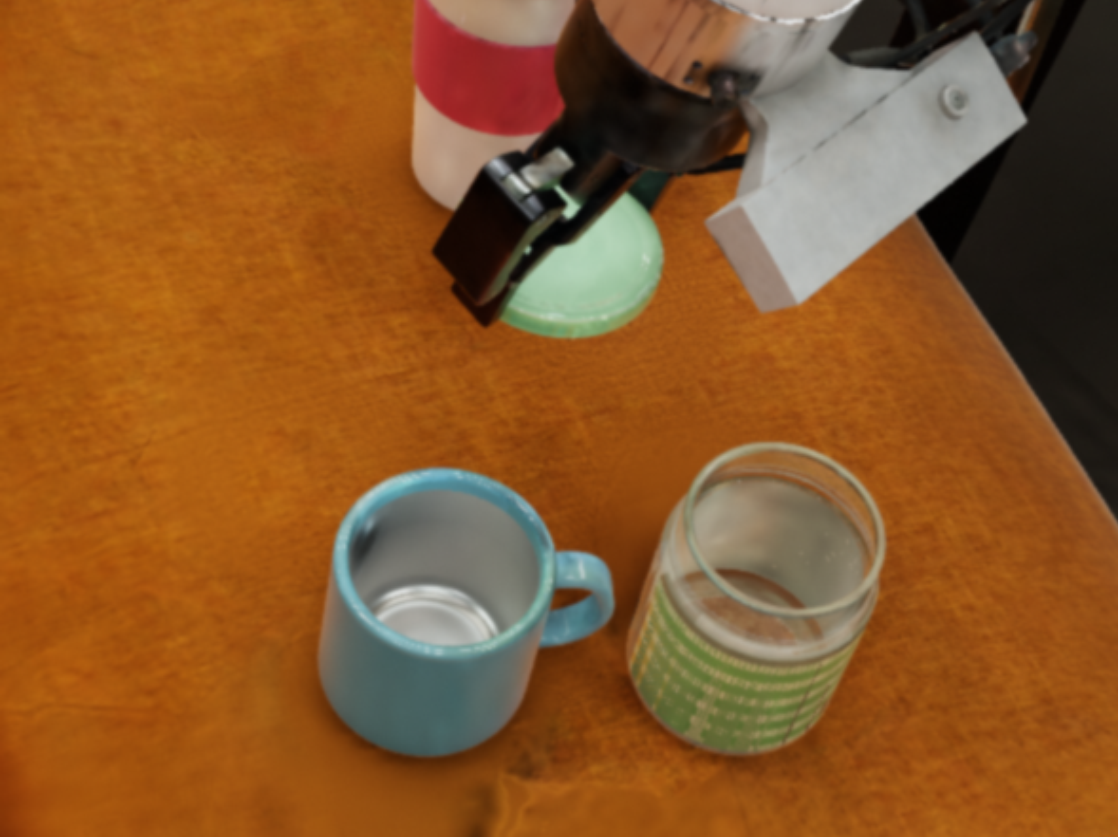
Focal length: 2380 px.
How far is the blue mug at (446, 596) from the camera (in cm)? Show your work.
Actual size ~ 11.0 cm
Edges: (334, 711), (533, 508)
Size in pixels = sqrt((533 - 334)**2 + (711 - 508)**2) = 284 px
Depth = focal length * actual size / size in pixels = 2380 * 11.0 / 284 = 92.2 cm
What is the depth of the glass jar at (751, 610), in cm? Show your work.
Actual size ~ 12.7 cm
Edges: (697, 747), (815, 452)
Size in pixels = sqrt((815 - 697)**2 + (747 - 452)**2) = 318 px
Depth = focal length * actual size / size in pixels = 2380 * 12.7 / 318 = 95.1 cm
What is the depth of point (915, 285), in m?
1.172
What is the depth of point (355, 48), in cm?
115.9
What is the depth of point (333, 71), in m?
1.146
